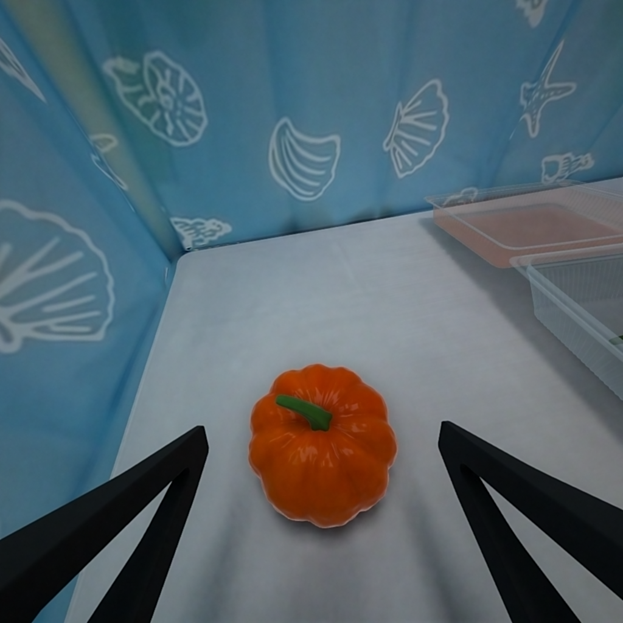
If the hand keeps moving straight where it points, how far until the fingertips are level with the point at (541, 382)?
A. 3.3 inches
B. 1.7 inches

A

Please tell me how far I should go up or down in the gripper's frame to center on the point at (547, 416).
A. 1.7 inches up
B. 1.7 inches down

B

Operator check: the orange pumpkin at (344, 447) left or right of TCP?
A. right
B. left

A

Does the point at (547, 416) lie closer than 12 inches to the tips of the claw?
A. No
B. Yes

B

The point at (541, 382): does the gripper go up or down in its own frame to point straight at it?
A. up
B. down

B

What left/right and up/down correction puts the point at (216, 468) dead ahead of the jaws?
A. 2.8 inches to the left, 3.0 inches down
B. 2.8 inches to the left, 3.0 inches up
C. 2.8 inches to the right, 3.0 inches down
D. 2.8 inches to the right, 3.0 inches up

A

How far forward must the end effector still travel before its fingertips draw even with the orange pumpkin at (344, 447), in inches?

0.5 inches

